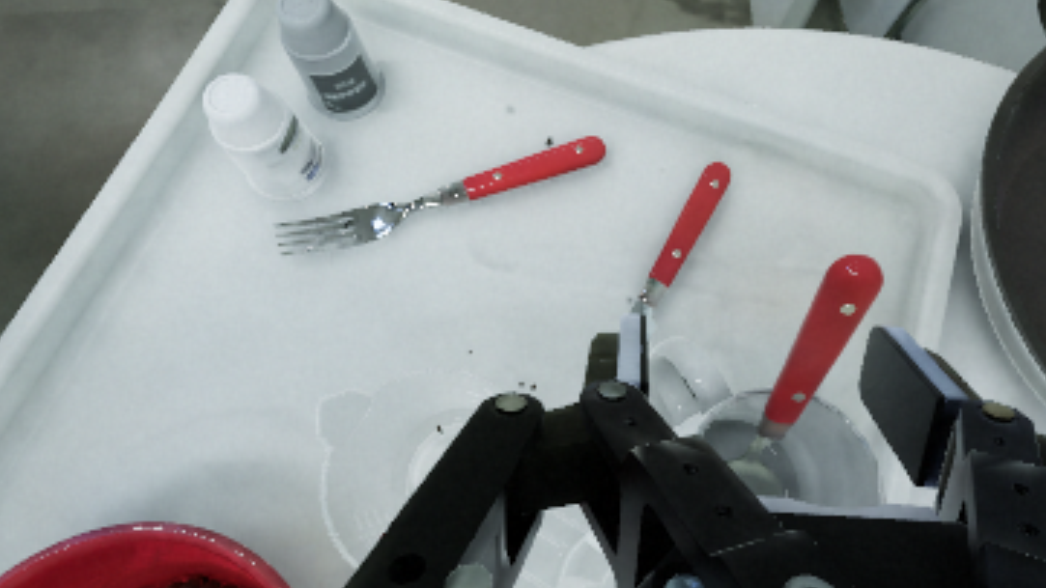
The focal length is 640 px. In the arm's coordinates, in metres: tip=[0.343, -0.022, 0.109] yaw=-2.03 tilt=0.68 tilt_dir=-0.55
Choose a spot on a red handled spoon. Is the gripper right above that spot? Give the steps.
Red handled spoon: pixel (838, 294)
Where the gripper would land: (654, 419)
Offset right in the picture ≈ 0.035 m
Offset up in the picture ≈ 0.026 m
Picture right, in the arm's axes = (cos(yaw), sin(yaw)) = (cos(-2.03), sin(-2.03)) = (-0.443, -0.896)
Picture up, in the arm's axes = (-sin(yaw), cos(yaw)) = (0.896, -0.443)
Move = offset right · picture right + offset up · picture up = 0.035 · (-0.443, -0.896) + 0.026 · (0.896, -0.443) = (0.008, -0.043) m
New position = tip + move = (0.343, -0.022) + (0.008, -0.043) = (0.351, -0.065) m
Length of the move = √(0.008² + (-0.043)²) = 0.044 m
Lined up (within 0.02 m)? 0.044 ≥ 0.02, so no
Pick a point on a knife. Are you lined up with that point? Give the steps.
Knife: pixel (699, 204)
Where the gripper would land: (654, 419)
Offset right in the picture ≈ 0.020 m
Offset up in the picture ≈ 0.124 m
Picture right, in the arm's axes = (cos(yaw), sin(yaw)) = (cos(-2.03), sin(-2.03)) = (-0.443, -0.896)
Picture up, in the arm's axes = (-sin(yaw), cos(yaw)) = (0.896, -0.443)
Move = offset right · picture right + offset up · picture up = 0.020 · (-0.443, -0.896) + 0.124 · (0.896, -0.443) = (0.102, -0.073) m
New position = tip + move = (0.343, -0.022) + (0.102, -0.073) = (0.445, -0.095) m
Length of the move = √(0.102² + (-0.073)²) = 0.125 m
Lined up (within 0.02 m)? 0.125 ≥ 0.02, so no
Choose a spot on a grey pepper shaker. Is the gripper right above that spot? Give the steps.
Grey pepper shaker: pixel (352, 82)
Where the gripper would land: (654, 419)
Offset right in the picture ≈ -0.182 m
Offset up in the picture ≈ 0.173 m
Picture right, in the arm's axes = (cos(yaw), sin(yaw)) = (cos(-2.03), sin(-2.03)) = (-0.443, -0.896)
Picture up, in the arm's axes = (-sin(yaw), cos(yaw)) = (0.896, -0.443)
Move = offset right · picture right + offset up · picture up = -0.182 · (-0.443, -0.896) + 0.173 · (0.896, -0.443) = (0.236, 0.086) m
New position = tip + move = (0.343, -0.022) + (0.236, 0.086) = (0.579, 0.064) m
Length of the move = √(0.236² + 0.086²) = 0.251 m
Lined up (within 0.02 m)? 0.251 ≥ 0.02, so no
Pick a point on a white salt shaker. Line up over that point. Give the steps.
White salt shaker: pixel (233, 105)
Where the gripper would land: (654, 419)
Offset right in the picture ≈ -0.215 m
Offset up in the picture ≈ 0.127 m
Picture right, in the arm's axes = (cos(yaw), sin(yaw)) = (cos(-2.03), sin(-2.03)) = (-0.443, -0.896)
Picture up, in the arm's axes = (-sin(yaw), cos(yaw)) = (0.896, -0.443)
Move = offset right · picture right + offset up · picture up = -0.215 · (-0.443, -0.896) + 0.127 · (0.896, -0.443) = (0.209, 0.136) m
New position = tip + move = (0.343, -0.022) + (0.209, 0.136) = (0.552, 0.114) m
Length of the move = √(0.209² + 0.136²) = 0.249 m
Lined up already (within 0.02 m)? 0.249 ≥ 0.02, so no
